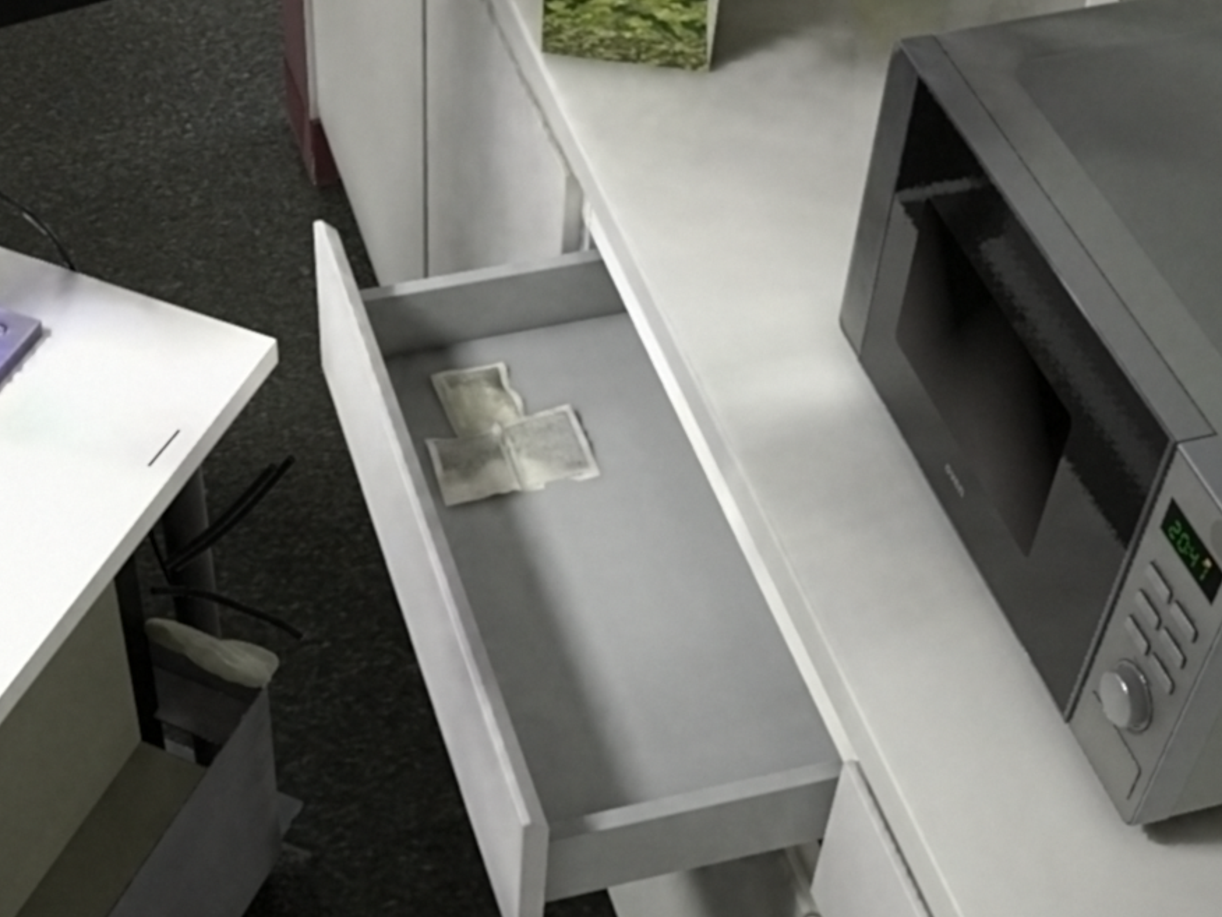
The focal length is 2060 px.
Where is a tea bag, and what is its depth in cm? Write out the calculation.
Pixel: (490, 398)
Opposite edges: (443, 407), (509, 384)
Size in the image = √((509 − 443)² + (407 − 384)²) = 70 px
True size ≈ 6.1 cm
Depth = focal length × true size ÷ size in the image = 2060 × 6.1 ÷ 70 = 179.5 cm
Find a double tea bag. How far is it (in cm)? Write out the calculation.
Pixel: (493, 472)
Opposite edges: (436, 474), (586, 439)
Size in the image = √((586 − 436)² + (474 − 439)²) = 154 px
True size ≈ 12.5 cm
Depth = focal length × true size ÷ size in the image = 2060 × 12.5 ÷ 154 = 167.2 cm
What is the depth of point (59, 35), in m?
3.226
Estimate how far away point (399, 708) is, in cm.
237.8
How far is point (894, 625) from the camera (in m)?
1.299
